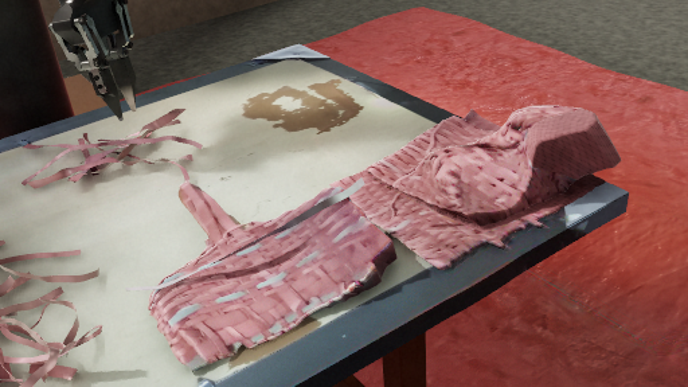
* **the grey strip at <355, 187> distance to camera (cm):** 65.9
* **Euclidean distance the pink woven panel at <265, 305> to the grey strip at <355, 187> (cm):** 13.9
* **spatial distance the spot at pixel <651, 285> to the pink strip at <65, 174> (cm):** 109.0
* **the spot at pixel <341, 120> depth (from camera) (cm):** 90.6
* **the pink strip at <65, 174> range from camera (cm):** 81.9
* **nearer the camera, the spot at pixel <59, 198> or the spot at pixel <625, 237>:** spot at pixel <59, 198>
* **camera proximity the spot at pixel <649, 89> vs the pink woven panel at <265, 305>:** pink woven panel at <265, 305>
